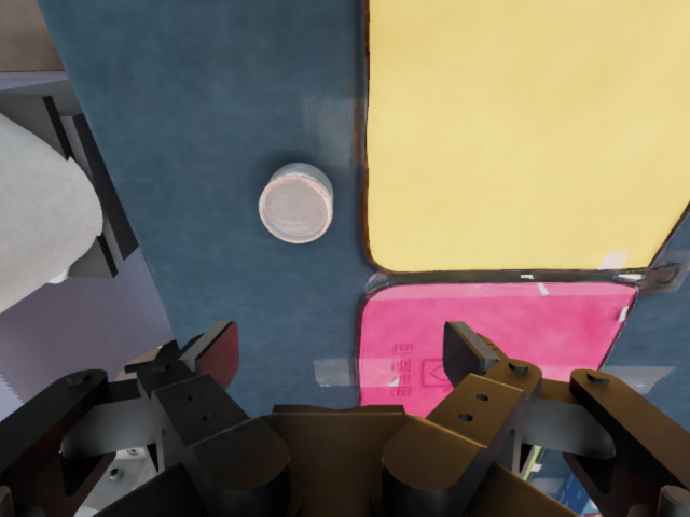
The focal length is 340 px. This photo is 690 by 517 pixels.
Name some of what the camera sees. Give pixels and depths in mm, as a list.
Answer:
- small round container (312, 172): 280 mm

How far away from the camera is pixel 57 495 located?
2.88 inches

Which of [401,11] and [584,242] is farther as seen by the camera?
[584,242]

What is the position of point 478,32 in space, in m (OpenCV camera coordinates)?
(0.093, -0.157, 0.240)

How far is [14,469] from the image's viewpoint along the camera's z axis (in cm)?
6.2

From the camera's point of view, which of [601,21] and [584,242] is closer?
[601,21]

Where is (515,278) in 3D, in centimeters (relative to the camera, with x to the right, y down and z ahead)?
(17.8, 2.1, 35.7)

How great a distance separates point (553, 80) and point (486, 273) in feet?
0.582

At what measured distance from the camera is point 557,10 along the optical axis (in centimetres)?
23.2

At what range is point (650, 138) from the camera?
0.909 ft

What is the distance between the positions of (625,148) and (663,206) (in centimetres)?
7.6

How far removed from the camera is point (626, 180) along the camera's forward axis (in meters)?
0.296

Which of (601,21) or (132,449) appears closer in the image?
(601,21)

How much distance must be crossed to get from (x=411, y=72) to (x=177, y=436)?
0.875 ft

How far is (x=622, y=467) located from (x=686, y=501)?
0.76 inches

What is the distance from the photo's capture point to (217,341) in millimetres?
119

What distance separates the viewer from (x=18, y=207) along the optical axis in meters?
0.250

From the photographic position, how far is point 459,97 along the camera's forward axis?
26.2cm
